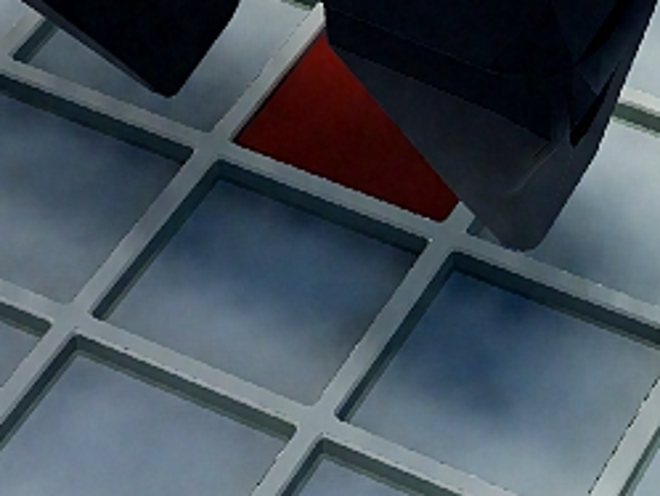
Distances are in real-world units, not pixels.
What's the as-the-crow-flies distance from pixel column 33, row 465 to pixel column 372, row 27?
Answer: Pixel column 33, row 465 and pixel column 372, row 27 sit about 9 centimeters from each other.
So how far is pixel column 9, row 338 from pixel column 650, row 428?
Answer: Measured in 3D, the distance from pixel column 9, row 338 to pixel column 650, row 428 is 7 centimeters.
What is the distance between the camera and pixel column 650, row 428?
Answer: By my estimate, pixel column 650, row 428 is 26 centimeters from the camera.
Could you check if pixel column 340, row 110 is closer to the camera than 60 centimeters?
Answer: Yes.
What's the range from the camera to pixel column 518, row 393?
Answer: Seen from the camera, pixel column 518, row 393 lies at a depth of 27 centimeters.
Looking at this photo, what's the depth of pixel column 372, row 27?
Answer: Pixel column 372, row 27 appears at a camera distance of 19 centimeters.
